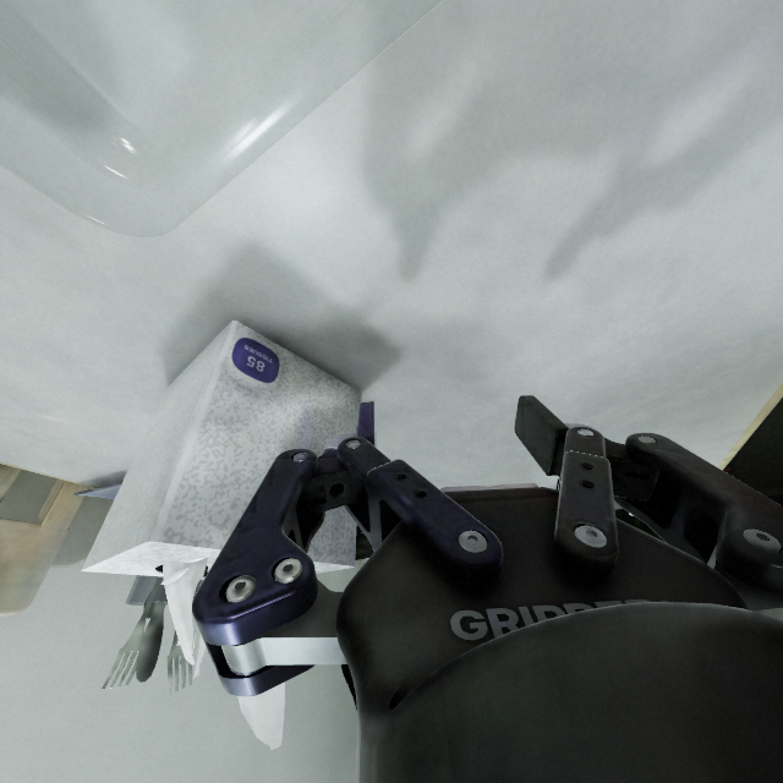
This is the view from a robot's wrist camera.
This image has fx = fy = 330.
[INFO] hand move to the fork @ x=135, y=646: 29 centimetres to the left; 30 centimetres down; 7 centimetres forward.
[INFO] the spot at x=525, y=361 separation from fingertips: 11 centimetres.
[INFO] end effector tip to the spot at x=647, y=345 distance: 18 centimetres.
